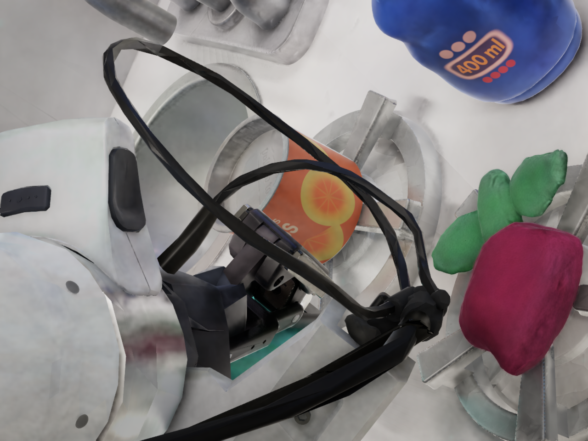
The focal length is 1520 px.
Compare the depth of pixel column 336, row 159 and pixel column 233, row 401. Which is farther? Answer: Pixel column 336, row 159, it's more distant.
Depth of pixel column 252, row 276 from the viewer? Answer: Its depth is about 63.2cm.
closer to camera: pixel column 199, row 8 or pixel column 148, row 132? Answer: Pretty sure it's pixel column 148, row 132.
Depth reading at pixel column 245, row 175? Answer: Depth: 56.0cm.
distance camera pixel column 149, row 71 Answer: I'd estimate 105.4cm.
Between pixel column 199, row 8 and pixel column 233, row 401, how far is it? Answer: Around 50.5cm, point to point.
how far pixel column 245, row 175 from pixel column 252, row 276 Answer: Just about 8.3cm.
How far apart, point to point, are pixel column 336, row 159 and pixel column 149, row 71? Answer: It's about 30.8cm.
